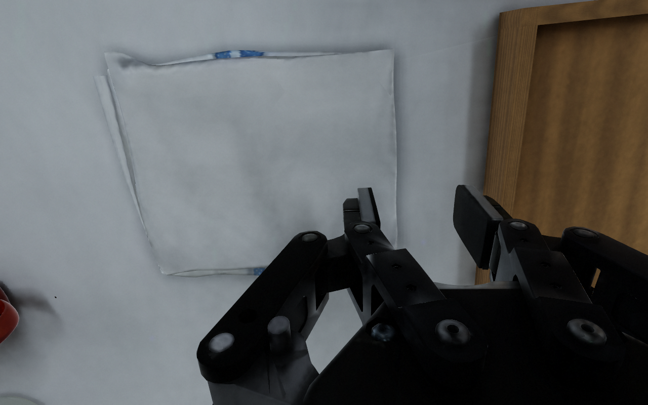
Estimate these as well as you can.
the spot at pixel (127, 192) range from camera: 24 cm
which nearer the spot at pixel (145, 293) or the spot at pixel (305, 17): the spot at pixel (305, 17)
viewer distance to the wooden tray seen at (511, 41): 18 cm
